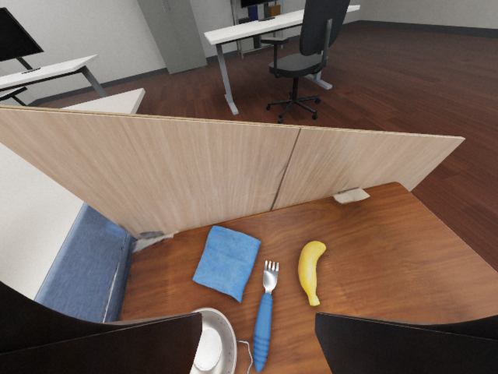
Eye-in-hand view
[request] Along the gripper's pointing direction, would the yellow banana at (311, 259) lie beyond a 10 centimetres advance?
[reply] Yes
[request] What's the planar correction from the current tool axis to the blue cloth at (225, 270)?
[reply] 5.0 centimetres left and 10.7 centimetres down
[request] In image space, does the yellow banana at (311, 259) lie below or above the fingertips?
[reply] Above
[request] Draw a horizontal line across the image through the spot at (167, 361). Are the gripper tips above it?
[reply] Yes
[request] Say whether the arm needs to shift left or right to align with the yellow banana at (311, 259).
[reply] Right
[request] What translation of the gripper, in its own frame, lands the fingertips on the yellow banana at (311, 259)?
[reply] 10.3 centimetres right, 7.1 centimetres down and 18.0 centimetres forward
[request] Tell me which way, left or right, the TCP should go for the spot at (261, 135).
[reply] Right
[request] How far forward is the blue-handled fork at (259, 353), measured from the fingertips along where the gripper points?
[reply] 11.6 centimetres
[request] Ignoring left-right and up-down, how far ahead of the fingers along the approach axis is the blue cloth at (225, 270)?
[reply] 20.2 centimetres
